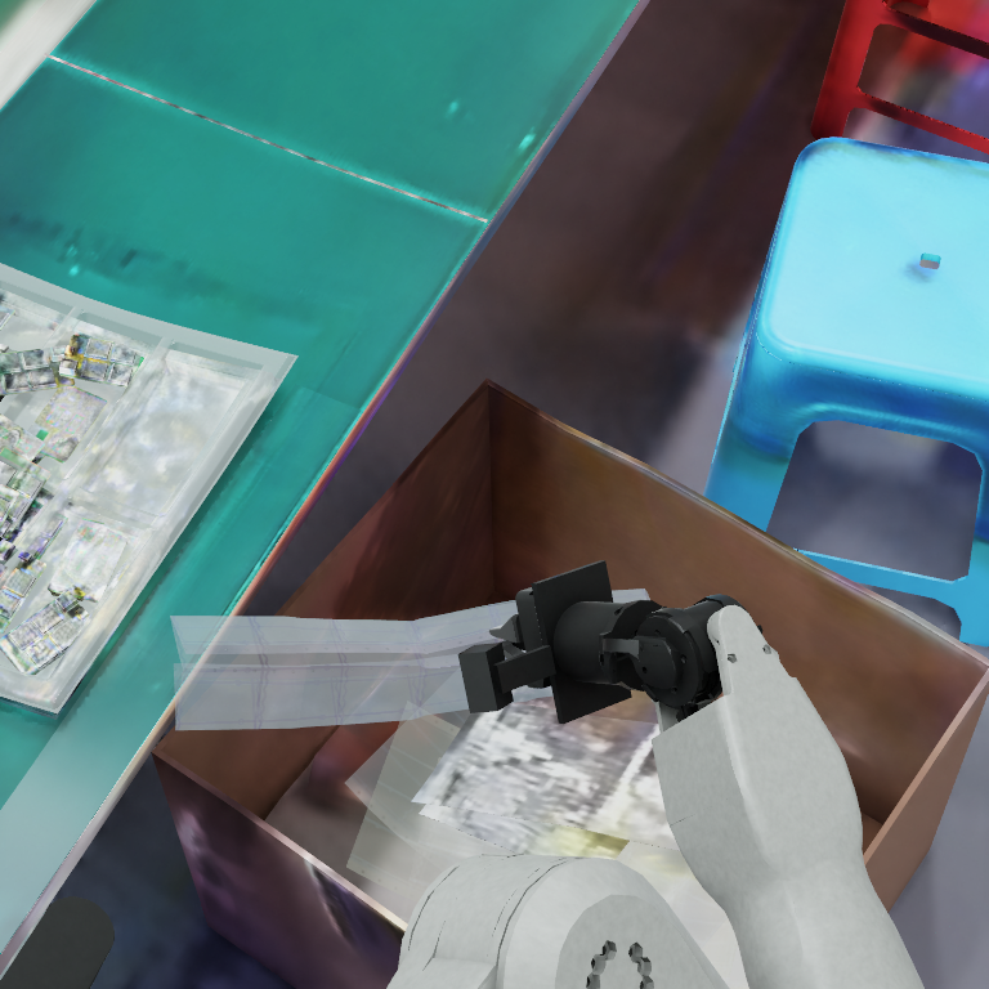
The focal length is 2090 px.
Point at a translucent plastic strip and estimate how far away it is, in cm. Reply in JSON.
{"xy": [285, 685], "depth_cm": 151.5}
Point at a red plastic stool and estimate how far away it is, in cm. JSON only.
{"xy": [836, 93], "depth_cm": 267.5}
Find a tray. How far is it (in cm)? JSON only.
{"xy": [157, 480], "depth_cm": 158.2}
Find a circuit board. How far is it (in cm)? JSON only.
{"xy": [25, 571], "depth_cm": 153.2}
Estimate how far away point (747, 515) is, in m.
2.251
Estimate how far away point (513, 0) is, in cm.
189.8
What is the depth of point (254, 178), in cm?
178.0
